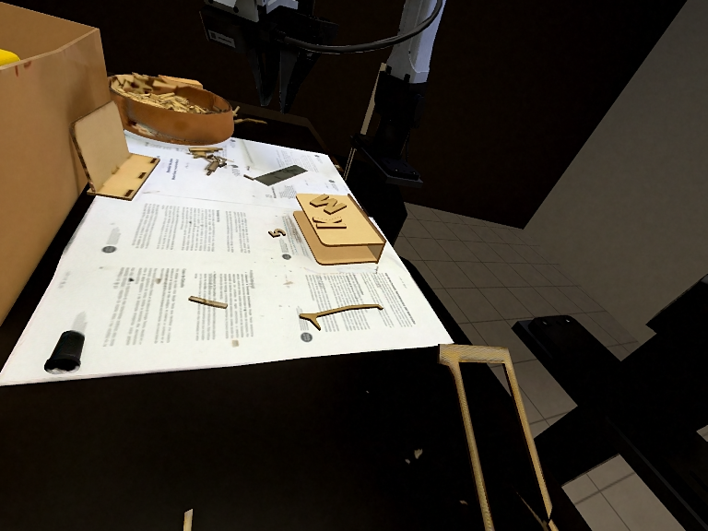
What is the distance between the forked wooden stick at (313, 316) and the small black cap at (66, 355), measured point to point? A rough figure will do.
15 centimetres
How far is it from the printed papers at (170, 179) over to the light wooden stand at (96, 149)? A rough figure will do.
7 centimetres
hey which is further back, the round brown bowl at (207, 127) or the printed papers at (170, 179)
The round brown bowl
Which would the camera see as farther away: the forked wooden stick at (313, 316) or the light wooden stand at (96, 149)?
The light wooden stand
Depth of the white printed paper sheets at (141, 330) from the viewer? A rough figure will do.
20 centimetres
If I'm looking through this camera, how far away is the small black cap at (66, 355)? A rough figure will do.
17 centimetres
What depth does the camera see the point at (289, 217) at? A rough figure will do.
37 centimetres
